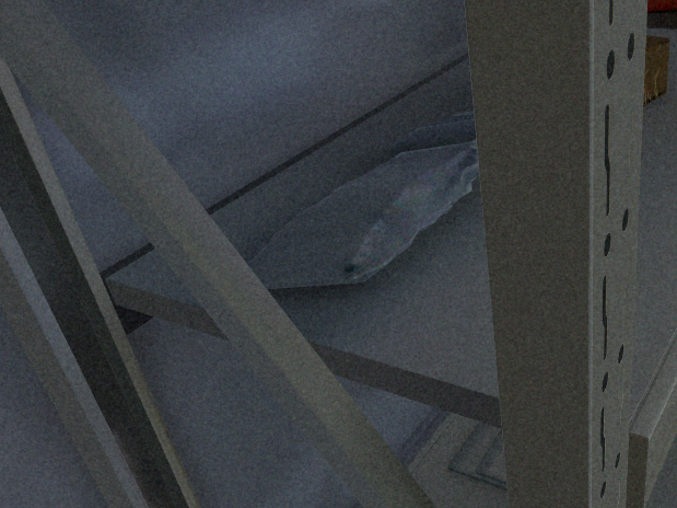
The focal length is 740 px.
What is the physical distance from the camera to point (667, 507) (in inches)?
31.97

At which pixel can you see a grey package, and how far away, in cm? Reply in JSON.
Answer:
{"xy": [313, 243], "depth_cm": 48.4}

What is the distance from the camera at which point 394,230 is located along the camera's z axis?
484 millimetres

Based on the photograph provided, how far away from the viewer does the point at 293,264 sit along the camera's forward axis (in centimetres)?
48.0

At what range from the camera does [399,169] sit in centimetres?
55.9

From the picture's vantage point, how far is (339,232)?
0.485m

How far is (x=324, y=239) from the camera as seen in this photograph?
484 millimetres

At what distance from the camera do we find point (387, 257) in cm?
48.5

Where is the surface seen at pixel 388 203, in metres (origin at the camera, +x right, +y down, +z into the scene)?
(0.034, -0.034, 0.499)

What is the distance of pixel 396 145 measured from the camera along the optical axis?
61.7 cm
